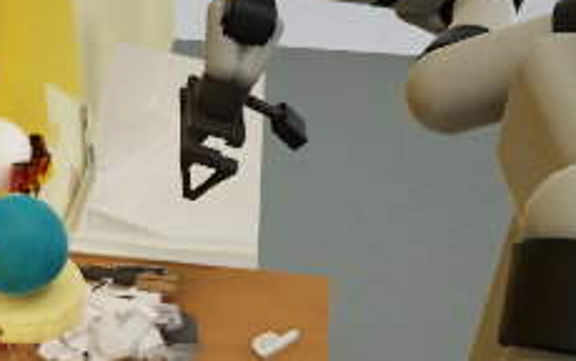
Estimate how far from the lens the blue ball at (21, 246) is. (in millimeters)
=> 676
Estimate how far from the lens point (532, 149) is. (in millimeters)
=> 697
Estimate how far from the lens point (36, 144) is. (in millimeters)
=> 1216
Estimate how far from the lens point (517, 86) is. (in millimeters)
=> 736
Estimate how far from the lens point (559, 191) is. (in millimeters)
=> 508
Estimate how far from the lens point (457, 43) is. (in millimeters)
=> 850
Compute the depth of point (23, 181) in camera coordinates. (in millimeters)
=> 1154
